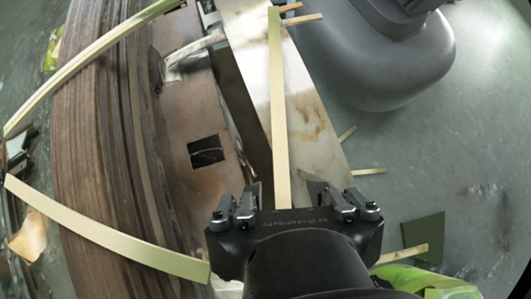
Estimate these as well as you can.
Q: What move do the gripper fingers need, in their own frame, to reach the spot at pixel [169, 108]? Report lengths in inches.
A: 5.6in left, then 2.8in up, then 3.1in forward
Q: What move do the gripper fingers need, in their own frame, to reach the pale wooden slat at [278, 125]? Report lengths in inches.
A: 0.2in left, then 2.1in up, then 0.6in forward
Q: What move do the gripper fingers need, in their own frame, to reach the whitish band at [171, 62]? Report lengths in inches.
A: 5.6in left, then 5.2in up, then 3.4in forward
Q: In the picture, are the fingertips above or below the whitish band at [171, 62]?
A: below
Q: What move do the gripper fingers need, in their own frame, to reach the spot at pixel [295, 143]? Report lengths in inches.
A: 0.5in right, then 1.4in up, then 0.7in forward
